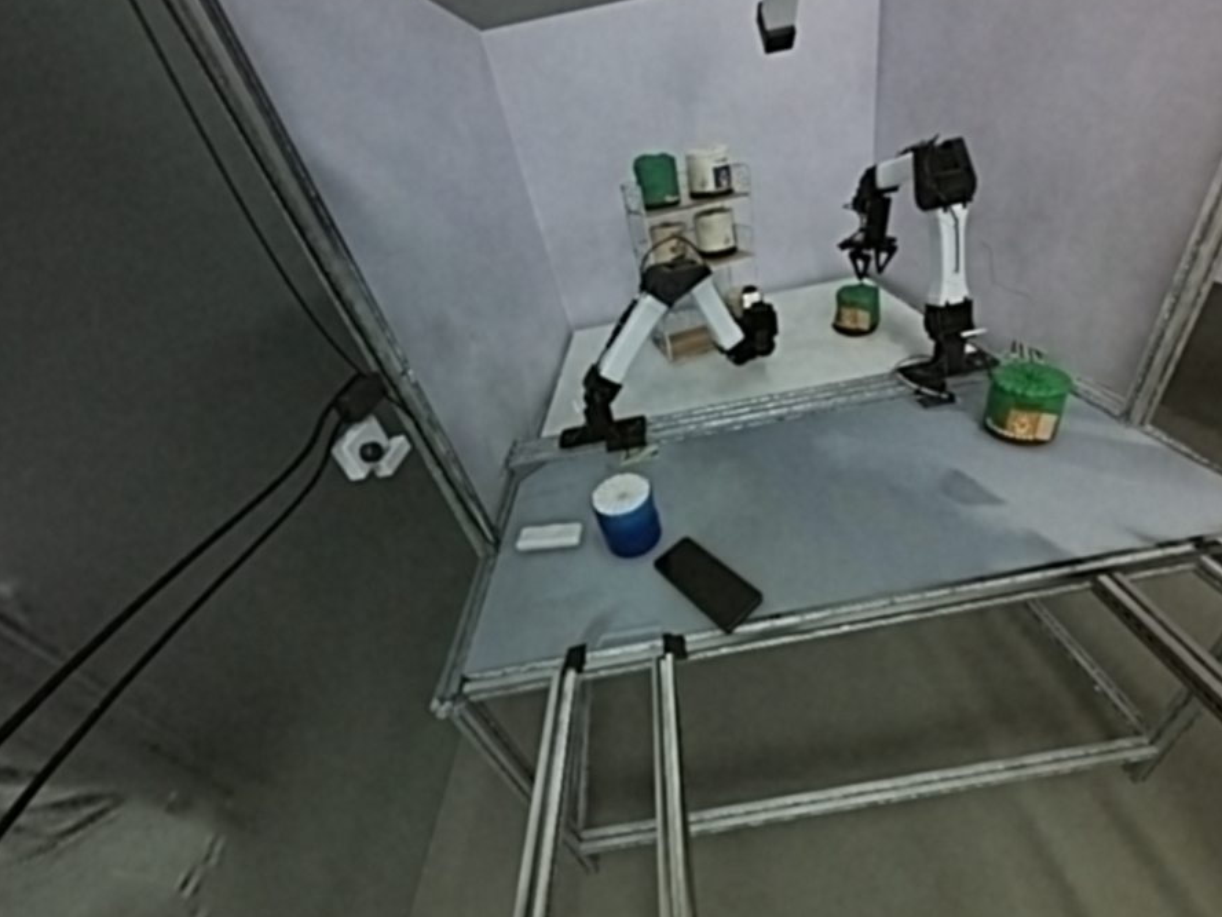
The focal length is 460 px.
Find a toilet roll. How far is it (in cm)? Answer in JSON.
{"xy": [625, 512], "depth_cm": 70.6}
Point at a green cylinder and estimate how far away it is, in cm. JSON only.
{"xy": [848, 322], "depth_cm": 128.3}
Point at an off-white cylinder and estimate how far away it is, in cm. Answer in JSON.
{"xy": [713, 183], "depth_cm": 118.9}
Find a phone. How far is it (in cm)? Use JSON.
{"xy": [725, 609], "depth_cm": 64.1}
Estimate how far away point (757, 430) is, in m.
1.005
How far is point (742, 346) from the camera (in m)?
1.058
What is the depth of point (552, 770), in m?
0.522
